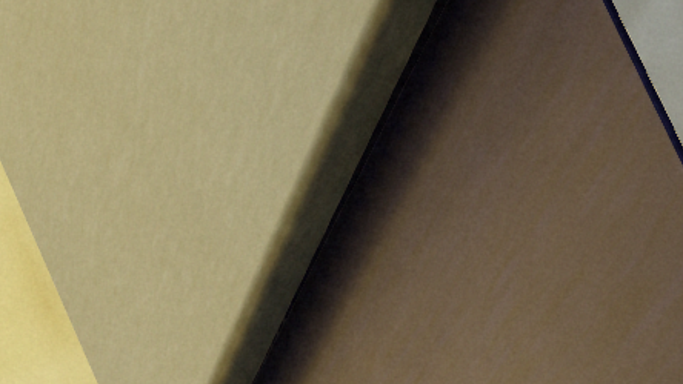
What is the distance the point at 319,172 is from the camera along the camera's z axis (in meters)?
0.932

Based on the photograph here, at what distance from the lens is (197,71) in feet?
3.259

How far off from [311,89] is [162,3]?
12.2 centimetres

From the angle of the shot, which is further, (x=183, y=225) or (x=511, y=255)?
(x=183, y=225)

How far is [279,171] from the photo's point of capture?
3.117ft

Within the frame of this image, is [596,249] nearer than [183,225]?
Yes

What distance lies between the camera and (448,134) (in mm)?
886

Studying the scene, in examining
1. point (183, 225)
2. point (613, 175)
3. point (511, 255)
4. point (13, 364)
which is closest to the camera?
point (613, 175)

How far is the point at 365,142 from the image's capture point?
924 millimetres

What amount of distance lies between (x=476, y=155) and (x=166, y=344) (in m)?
0.304

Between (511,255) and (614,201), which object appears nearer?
(614,201)

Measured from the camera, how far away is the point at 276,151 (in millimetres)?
946

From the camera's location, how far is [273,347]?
112.9 cm

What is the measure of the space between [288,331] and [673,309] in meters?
0.335

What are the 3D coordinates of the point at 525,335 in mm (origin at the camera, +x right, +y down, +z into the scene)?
(47, 37, 885)

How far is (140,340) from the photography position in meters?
1.189

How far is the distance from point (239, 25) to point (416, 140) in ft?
0.203

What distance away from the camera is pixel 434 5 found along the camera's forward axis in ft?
2.833

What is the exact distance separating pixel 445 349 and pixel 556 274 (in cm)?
11.2

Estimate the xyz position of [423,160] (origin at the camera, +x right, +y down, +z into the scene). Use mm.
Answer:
(22, -8, 912)

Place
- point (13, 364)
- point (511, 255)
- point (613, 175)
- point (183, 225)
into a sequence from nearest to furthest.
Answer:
point (613, 175)
point (511, 255)
point (183, 225)
point (13, 364)

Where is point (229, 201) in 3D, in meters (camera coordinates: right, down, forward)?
(-0.033, 0.003, 1.011)

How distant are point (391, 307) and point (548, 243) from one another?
0.491ft
